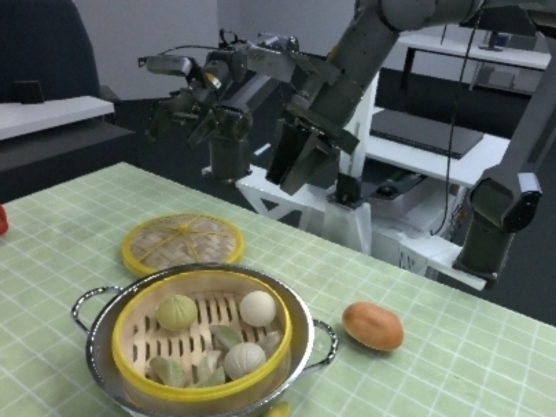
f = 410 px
The orange brown potato near (372,327) has a width of 0.059 metres.
Seen from the camera, the round pale green bun near (177,307) lies at a depth of 0.539 metres.
The estimate for the length of the orange brown potato near (372,327) is 0.091 metres.
The distance between the lens and the orange brown potato near (372,327) is 0.583 metres.
